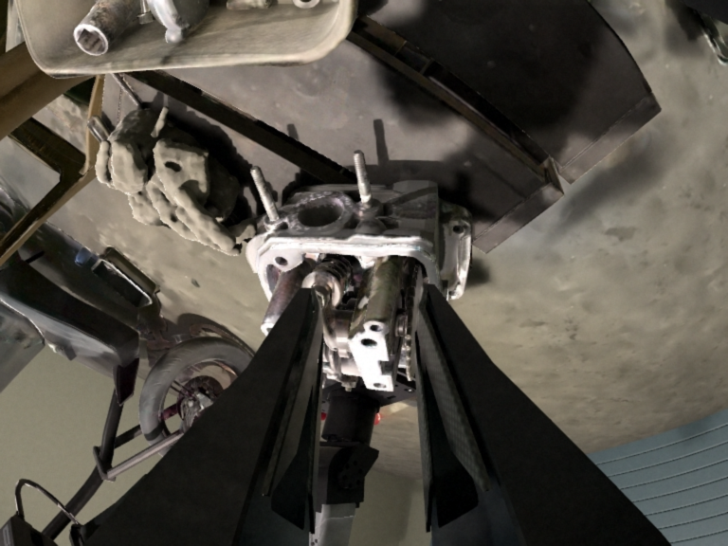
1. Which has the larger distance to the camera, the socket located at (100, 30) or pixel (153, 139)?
pixel (153, 139)
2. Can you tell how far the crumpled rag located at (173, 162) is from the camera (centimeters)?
19.5 cm
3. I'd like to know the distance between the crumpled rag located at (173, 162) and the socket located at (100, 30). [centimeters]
9.4 cm
